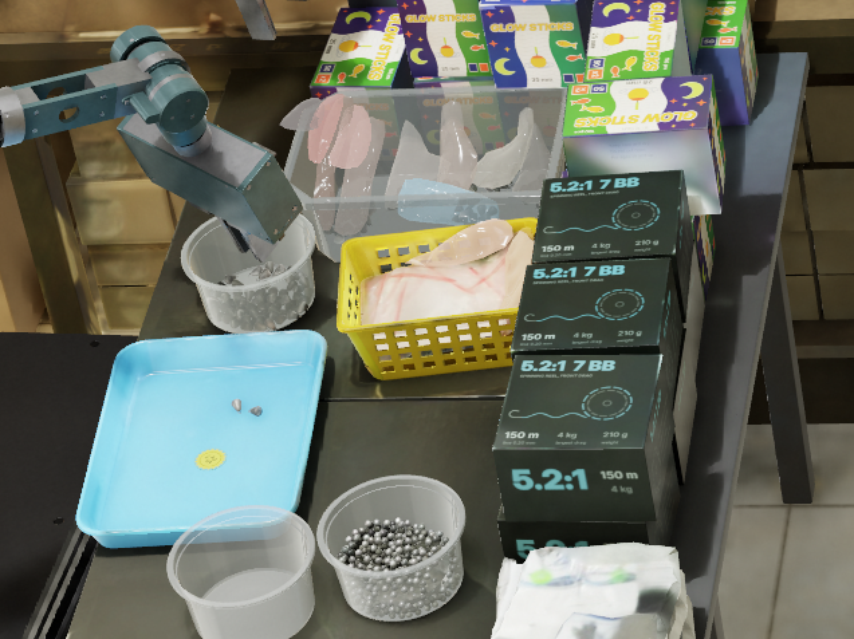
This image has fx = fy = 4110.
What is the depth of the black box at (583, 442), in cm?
341.3
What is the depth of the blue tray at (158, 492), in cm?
351.2
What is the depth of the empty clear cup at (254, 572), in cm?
330.5
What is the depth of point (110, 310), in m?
4.290
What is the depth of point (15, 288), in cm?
445.6
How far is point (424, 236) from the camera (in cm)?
360.1
